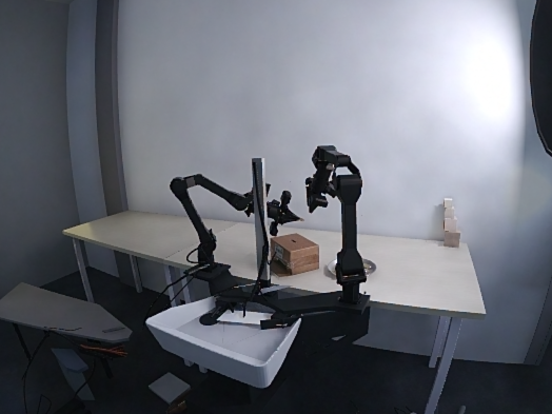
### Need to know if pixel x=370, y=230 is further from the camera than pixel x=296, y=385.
yep

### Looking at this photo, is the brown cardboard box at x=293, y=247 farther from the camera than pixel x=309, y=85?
nope

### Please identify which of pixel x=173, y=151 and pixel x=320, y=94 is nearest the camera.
pixel x=320, y=94

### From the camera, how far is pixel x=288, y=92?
around 5.6 feet

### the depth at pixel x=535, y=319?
around 4.3 feet

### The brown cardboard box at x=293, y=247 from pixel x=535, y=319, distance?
around 4.8 feet

